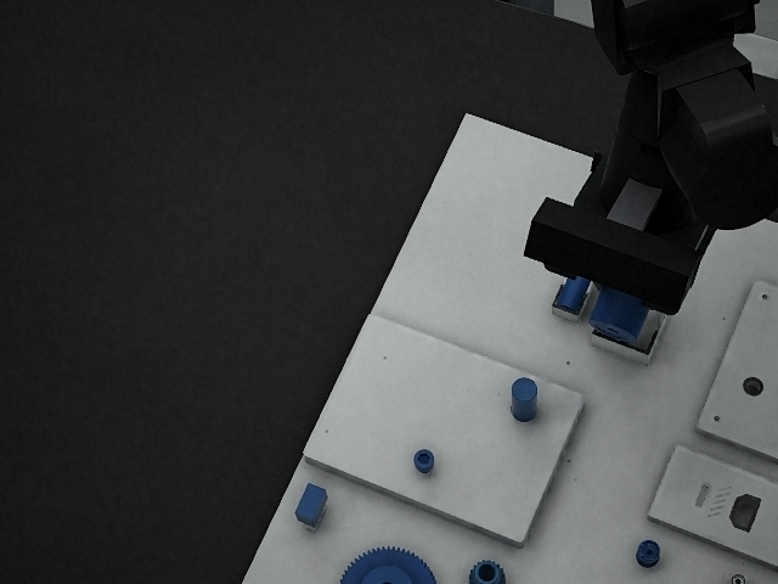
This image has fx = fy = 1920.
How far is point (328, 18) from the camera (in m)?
1.370
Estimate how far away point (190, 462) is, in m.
1.243
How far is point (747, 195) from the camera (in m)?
1.013
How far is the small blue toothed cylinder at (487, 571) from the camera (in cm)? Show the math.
True size ≈ 2.0 cm
Opposite edges: (470, 571), (502, 571)
Apparent size = 502 - 470 = 32 px
Depth = focal length · true size / apparent size = 1920 · 2.0 / 32 = 120.0 cm
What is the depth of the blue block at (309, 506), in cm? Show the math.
True size ≈ 2.5 cm
Opposite edges: (303, 523), (319, 486)
Apparent size = √((319 - 303)² + (523 - 486)²) = 40 px
Depth = focal length · true size / apparent size = 1920 · 2.5 / 40 = 120.0 cm
